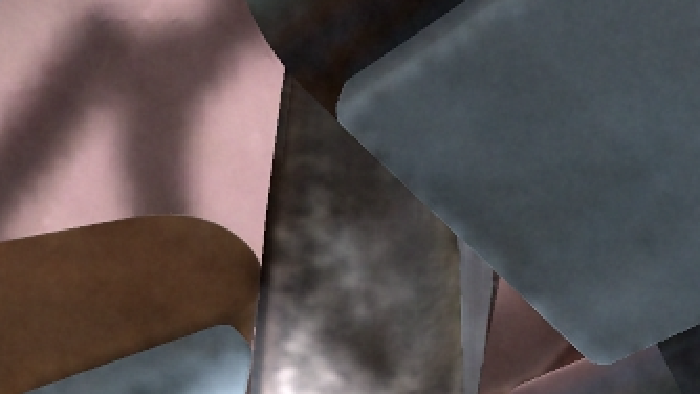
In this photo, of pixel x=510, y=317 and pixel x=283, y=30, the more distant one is pixel x=510, y=317.
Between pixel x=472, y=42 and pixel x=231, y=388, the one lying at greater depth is pixel x=231, y=388.
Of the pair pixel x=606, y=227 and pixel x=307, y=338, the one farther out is pixel x=307, y=338.
